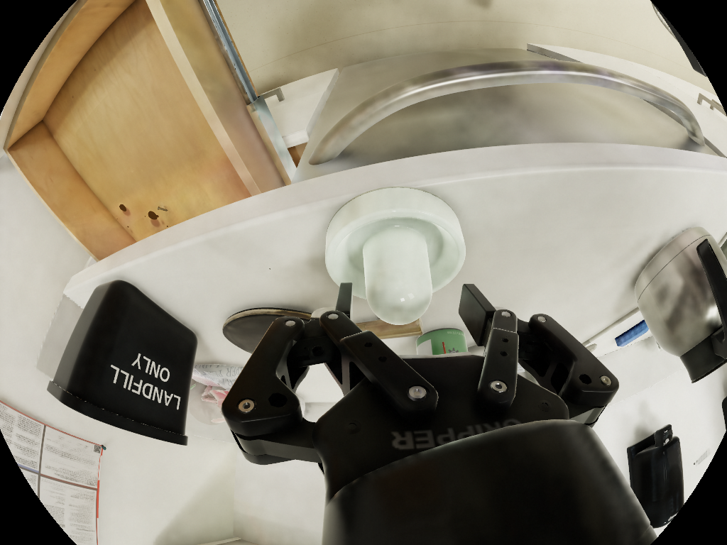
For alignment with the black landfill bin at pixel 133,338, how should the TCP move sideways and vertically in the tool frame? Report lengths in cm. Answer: I'd say 29.0 cm left and 7.9 cm down.
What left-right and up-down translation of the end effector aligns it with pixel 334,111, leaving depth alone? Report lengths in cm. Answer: The move is 6.8 cm left and 15.9 cm up.
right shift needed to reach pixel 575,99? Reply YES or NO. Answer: YES
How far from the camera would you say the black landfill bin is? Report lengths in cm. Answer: About 22.7 cm.
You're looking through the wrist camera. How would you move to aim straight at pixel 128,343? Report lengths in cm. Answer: The offset is 29.0 cm left and 8.0 cm down.
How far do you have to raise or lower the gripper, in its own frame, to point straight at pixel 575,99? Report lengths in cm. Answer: Target offset 20.3 cm up.
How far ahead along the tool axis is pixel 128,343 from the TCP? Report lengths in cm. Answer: Approximately 2.0 cm.
